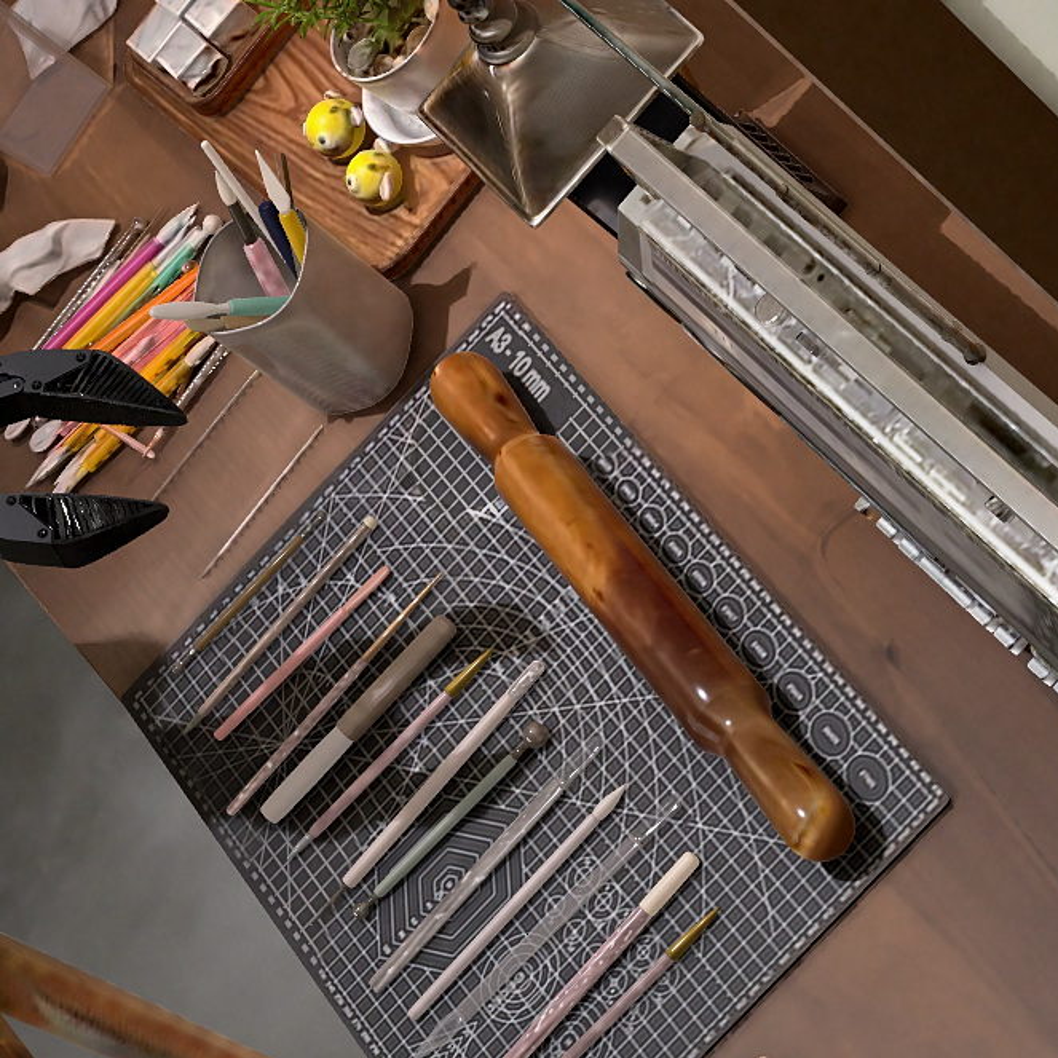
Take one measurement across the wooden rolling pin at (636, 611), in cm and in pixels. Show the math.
Real size ≈ 4.2 cm
Edges: (608, 634), (674, 580)
Size in the image = √((674 − 608)² + (634 − 580)²) = 85 px
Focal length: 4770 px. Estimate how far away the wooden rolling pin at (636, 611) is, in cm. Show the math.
Distance = focal length × real size ÷ size in the image = 4770 × 4.2 ÷ 85 = 235.7 cm
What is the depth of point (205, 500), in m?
2.58
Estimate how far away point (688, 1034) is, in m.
2.23
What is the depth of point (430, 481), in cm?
247.8
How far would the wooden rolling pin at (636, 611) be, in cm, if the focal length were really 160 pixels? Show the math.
Distance = focal length × real size ÷ size in the image = 160 × 4.2 ÷ 85 = 7.9 cm
